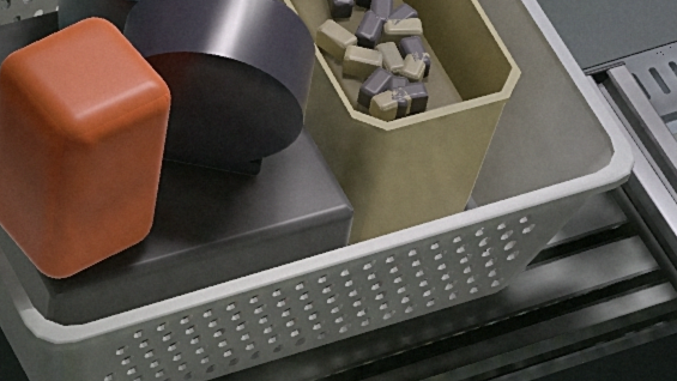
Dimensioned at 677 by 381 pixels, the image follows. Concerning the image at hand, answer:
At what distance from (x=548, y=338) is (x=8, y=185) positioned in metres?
0.283

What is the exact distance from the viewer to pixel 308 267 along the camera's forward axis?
220.2cm

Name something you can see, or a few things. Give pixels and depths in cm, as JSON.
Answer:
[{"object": "orange-red box", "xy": [100, 132], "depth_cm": 214.5}, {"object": "white basket", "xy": [590, 155], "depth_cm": 229.0}]

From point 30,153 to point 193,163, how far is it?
0.120 m

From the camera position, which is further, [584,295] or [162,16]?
[584,295]

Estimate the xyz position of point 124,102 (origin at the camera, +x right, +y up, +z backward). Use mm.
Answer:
(-91, 37, -2151)

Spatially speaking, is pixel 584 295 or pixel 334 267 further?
pixel 584 295

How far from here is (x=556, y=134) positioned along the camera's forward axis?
2.310 m

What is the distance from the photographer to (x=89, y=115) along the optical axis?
2.143 meters

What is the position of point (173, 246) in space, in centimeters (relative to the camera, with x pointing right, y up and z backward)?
(-7.3, -2.5, -223.8)

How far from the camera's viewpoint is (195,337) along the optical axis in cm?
228.4

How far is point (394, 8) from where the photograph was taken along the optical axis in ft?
7.707

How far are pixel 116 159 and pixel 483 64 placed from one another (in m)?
0.228

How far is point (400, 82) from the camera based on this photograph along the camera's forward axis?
2.307m

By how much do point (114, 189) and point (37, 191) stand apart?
33 mm

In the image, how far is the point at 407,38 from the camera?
232.5 centimetres

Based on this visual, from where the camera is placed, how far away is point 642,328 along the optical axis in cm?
236.7
